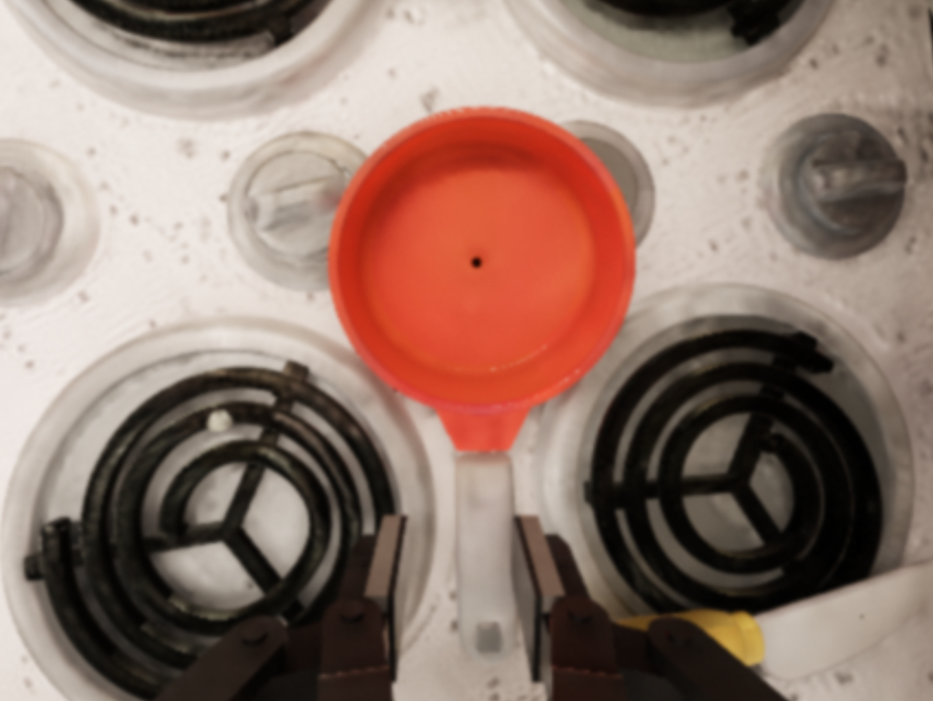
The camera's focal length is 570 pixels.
<question>Which ways, and how much each, should the gripper shift so its fingertips land on the stove knob @ (18, 209)?</question>
<answer>5.3 inches to the left / 3.7 inches up / 1.5 inches forward</answer>
<question>Which ways, and how much each, should the gripper shift so its fingertips land on the red pan @ (404, 255)?</question>
<answer>0.7 inches to the left / 3.1 inches up / 1.8 inches forward</answer>
<question>Which ways, and how much each, should the gripper shift so its fingertips land on the knife @ (894, 594)?</question>
<answer>5.5 inches to the right / 1.1 inches down / 0.9 inches forward</answer>
